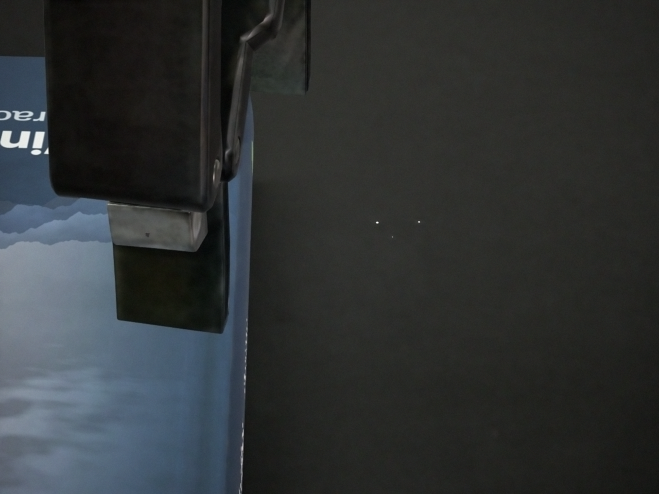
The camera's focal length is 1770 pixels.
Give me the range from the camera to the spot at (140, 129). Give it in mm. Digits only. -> 285
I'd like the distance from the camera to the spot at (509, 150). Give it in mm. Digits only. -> 581
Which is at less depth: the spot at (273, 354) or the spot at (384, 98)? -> spot at (273, 354)
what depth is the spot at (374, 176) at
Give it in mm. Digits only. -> 566
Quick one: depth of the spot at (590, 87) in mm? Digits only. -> 615
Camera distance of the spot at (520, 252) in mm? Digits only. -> 536
